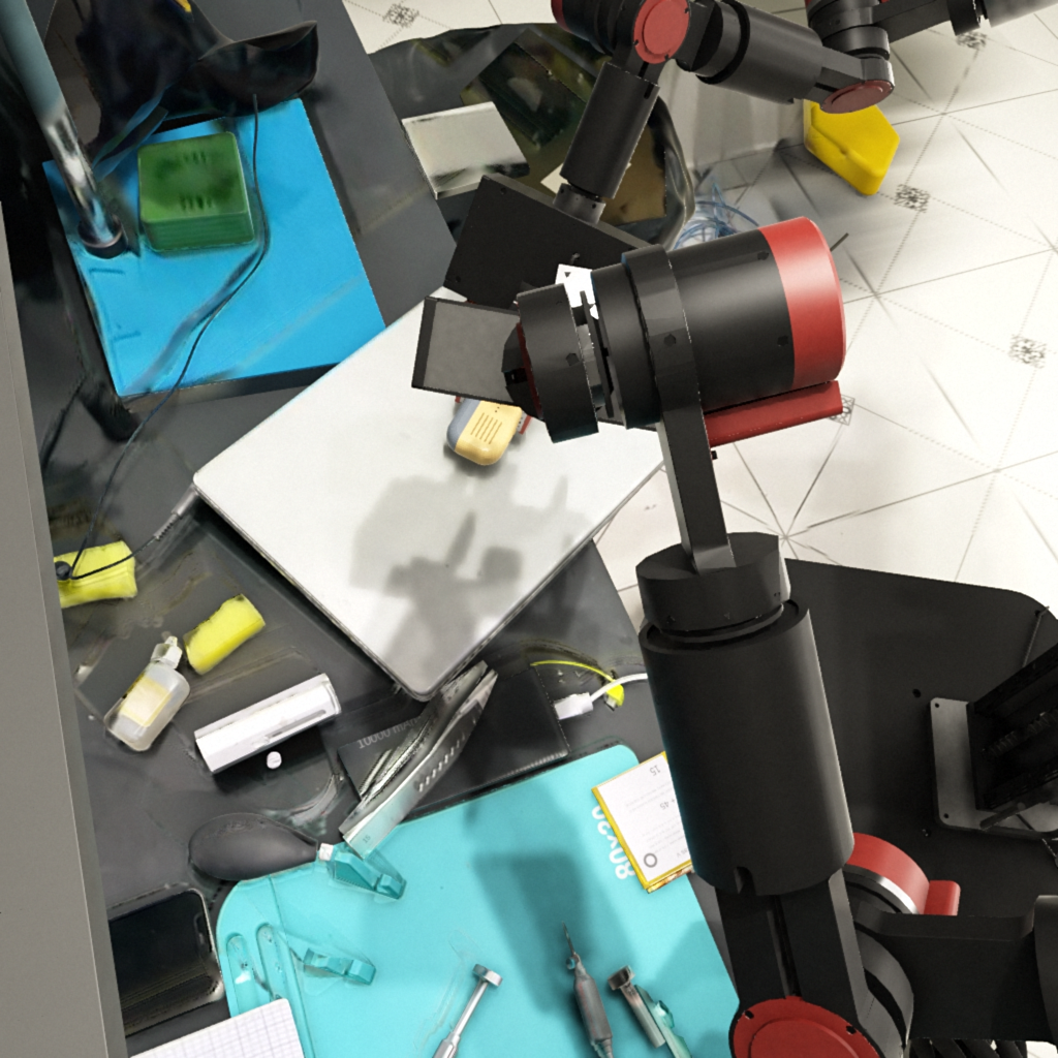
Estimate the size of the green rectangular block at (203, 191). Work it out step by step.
True size: about 9.3 cm
Endpoints: (139, 202), (245, 185)
Apparent size = sqrt((245 - 139)^2 + (202 - 185)^2) = 107 px
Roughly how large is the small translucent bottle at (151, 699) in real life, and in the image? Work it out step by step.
True size: about 6.7 cm
Endpoints: (122, 740), (177, 664)
Apparent size = sqrt((177 - 122)^2 + (740 - 664)^2) = 94 px
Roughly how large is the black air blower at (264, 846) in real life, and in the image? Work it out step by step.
True size: about 8.4 cm
Endpoints: (188, 846), (317, 846)
Apparent size = 317 - 188 = 129 px
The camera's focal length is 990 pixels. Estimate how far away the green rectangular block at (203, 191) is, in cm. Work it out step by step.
Distance from the camera = focal length * true size / apparent size = 990 * 9.3 / 107 = 86.0 cm
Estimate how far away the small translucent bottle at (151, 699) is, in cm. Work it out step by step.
Distance from the camera = focal length * true size / apparent size = 990 * 6.7 / 94 = 70.6 cm
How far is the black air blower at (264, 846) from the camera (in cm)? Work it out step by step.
Distance from the camera = focal length * true size / apparent size = 990 * 8.4 / 129 = 64.5 cm
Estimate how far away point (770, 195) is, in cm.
225.4
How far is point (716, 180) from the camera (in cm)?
226.7
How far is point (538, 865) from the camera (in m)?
0.683
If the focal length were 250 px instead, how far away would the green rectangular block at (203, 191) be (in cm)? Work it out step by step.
Distance from the camera = focal length * true size / apparent size = 250 * 9.3 / 107 = 21.7 cm
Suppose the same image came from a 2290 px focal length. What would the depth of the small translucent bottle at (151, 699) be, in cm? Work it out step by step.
Distance from the camera = focal length * true size / apparent size = 2290 * 6.7 / 94 = 163.2 cm
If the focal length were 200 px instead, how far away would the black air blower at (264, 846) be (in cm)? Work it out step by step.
Distance from the camera = focal length * true size / apparent size = 200 * 8.4 / 129 = 13.0 cm
